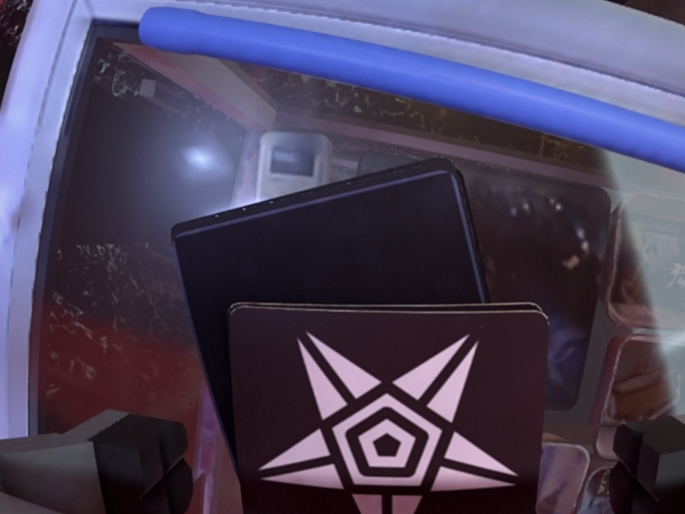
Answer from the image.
Hey, is the star sticker card at <484, 308> within 3.7 inches of your fingertips right now? Format: JSON

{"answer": true}

Verify: TCP axis passes within 0.6 inches of point <540, 400>. Format: JSON

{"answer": false}

which direction should the robot hand go, and how much, to face point <191, 226> straight on
[inches] Format: JSON Count right and down as positive.

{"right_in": -1.8, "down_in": -1.6}

